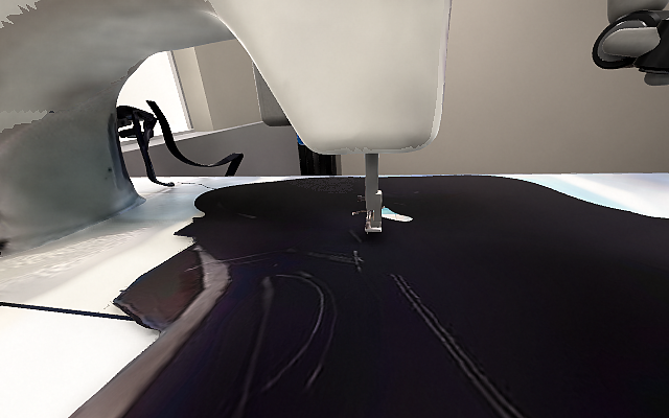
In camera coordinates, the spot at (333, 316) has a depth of 10.3cm.
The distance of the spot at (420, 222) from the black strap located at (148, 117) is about 28.8cm.
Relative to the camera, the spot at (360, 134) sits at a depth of 10.4cm.
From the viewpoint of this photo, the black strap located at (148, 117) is 24.5cm away.
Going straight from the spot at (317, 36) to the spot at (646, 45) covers 44.2cm.
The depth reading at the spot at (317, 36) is 9.0cm.
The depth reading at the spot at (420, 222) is 18.4cm.
